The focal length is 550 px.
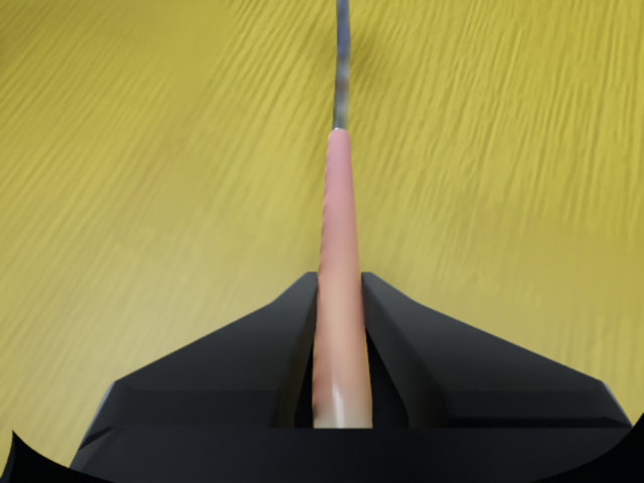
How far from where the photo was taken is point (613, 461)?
0.050 ft

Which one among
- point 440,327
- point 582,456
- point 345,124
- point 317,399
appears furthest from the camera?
point 345,124

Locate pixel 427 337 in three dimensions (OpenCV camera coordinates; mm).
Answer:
(15, 13, 76)

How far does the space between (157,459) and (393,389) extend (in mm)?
71

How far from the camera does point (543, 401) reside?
0.056 metres

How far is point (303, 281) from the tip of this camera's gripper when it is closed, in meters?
0.019

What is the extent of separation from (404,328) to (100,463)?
1.78 inches

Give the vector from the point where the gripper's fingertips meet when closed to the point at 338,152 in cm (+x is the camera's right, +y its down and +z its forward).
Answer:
(0.0, -3.6, 0.5)

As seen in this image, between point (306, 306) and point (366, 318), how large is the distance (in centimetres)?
2.4

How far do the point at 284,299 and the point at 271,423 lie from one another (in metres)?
0.047

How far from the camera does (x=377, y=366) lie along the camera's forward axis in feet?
0.386

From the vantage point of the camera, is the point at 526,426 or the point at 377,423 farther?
the point at 377,423

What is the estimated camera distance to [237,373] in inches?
2.43

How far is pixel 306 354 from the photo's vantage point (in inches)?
3.55

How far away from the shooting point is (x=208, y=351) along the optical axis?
0.228ft

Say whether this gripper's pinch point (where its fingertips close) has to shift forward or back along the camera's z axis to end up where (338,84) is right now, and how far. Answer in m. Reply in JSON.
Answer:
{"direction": "forward", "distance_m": 0.019}

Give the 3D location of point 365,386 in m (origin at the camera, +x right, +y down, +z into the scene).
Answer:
(0.009, 0.029, 0.108)

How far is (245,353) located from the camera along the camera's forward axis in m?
0.069

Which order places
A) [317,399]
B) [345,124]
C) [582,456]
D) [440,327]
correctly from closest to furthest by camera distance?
1. [582,456]
2. [440,327]
3. [317,399]
4. [345,124]

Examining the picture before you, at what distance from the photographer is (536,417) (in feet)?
0.177

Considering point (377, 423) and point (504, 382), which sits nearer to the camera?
point (504, 382)

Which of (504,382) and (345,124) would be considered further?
(345,124)

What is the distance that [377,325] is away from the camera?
0.099 metres

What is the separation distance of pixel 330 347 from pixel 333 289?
0.013 m

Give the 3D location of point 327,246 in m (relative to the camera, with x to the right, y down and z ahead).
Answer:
(0.001, 0.001, 0.123)

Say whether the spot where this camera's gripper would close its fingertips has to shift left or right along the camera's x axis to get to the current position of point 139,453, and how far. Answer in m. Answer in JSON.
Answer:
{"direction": "left", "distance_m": 0.021}
